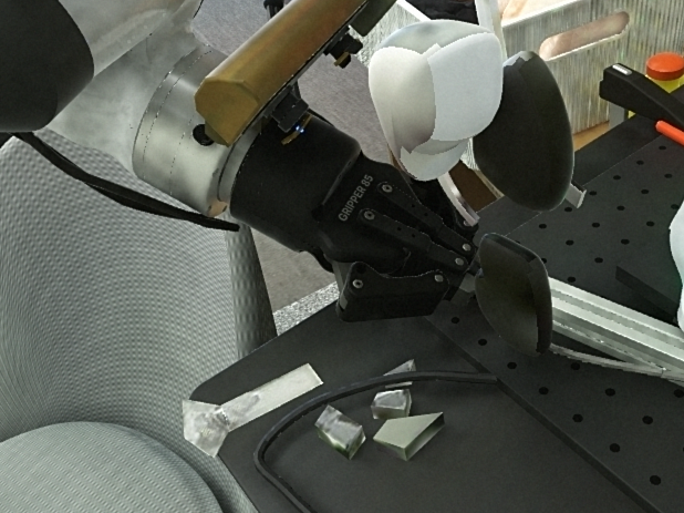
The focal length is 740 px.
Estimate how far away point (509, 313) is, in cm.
37.0
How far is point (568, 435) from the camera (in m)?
0.389
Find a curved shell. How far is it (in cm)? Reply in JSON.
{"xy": [451, 65], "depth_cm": 23.2}
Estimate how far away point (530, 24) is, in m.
0.673
